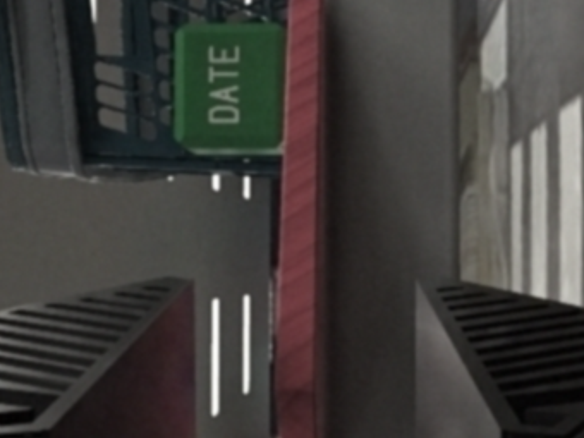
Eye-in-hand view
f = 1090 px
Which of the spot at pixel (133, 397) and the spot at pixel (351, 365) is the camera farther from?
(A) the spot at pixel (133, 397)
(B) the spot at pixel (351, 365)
B
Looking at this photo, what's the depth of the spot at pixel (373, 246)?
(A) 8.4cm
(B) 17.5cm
B
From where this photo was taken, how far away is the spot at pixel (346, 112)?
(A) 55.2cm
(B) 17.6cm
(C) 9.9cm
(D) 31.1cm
B
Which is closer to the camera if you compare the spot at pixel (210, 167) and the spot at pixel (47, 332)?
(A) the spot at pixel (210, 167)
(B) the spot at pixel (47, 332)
B
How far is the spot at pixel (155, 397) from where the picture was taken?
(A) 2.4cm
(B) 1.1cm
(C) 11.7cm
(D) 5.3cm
C
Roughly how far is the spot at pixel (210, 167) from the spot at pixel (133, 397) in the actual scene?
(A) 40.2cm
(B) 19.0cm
A
